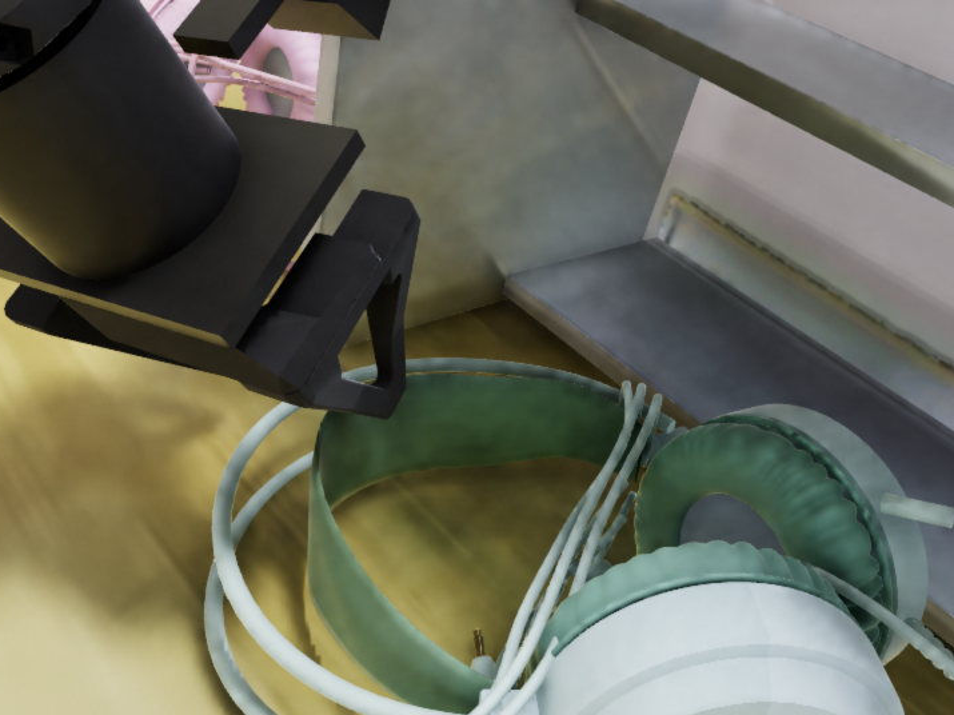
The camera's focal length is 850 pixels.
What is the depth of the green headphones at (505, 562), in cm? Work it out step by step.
Actual size ≈ 21.2 cm
Opposite edges: (212, 562), (926, 562)
Size in the image = 926 - 212 = 714 px
Distance = focal length × actual size / size in the image = 850 × 21.2 / 714 = 25.2 cm
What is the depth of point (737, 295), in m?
0.514
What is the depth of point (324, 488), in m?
0.304
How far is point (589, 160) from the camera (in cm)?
45.4
